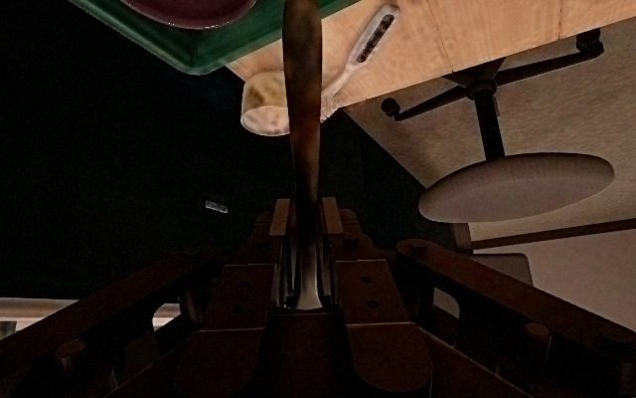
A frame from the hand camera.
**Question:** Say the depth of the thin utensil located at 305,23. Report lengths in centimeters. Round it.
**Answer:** 16 cm

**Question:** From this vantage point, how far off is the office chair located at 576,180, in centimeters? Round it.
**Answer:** 96 cm

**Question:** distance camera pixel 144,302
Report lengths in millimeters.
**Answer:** 91 mm

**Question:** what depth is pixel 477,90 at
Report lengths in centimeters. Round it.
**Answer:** 120 cm

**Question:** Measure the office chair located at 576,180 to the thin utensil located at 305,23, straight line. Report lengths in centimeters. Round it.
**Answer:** 102 cm

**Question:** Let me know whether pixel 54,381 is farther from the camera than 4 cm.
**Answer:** yes

